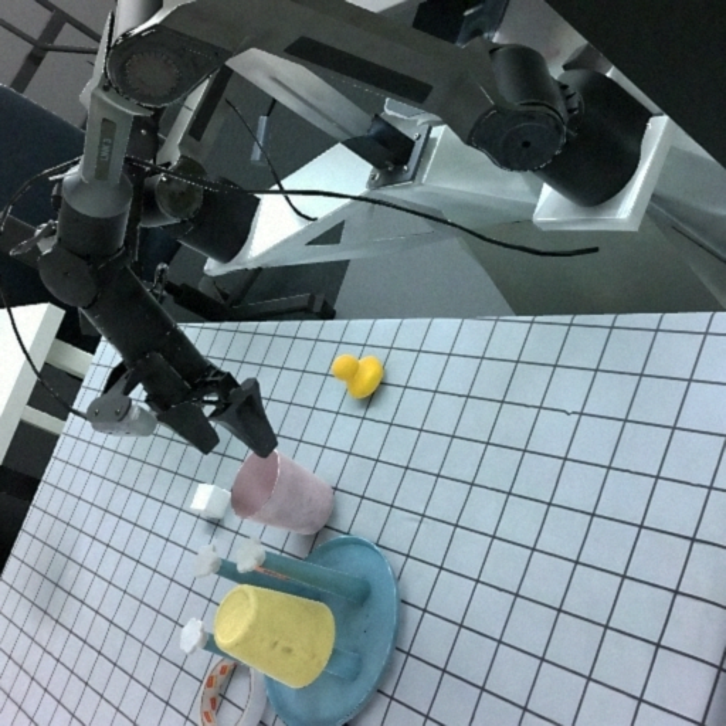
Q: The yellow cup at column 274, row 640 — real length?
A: 10.2 centimeters.
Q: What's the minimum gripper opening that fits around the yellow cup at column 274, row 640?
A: 6.9 centimeters.
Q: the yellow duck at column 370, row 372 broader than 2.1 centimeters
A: Yes.
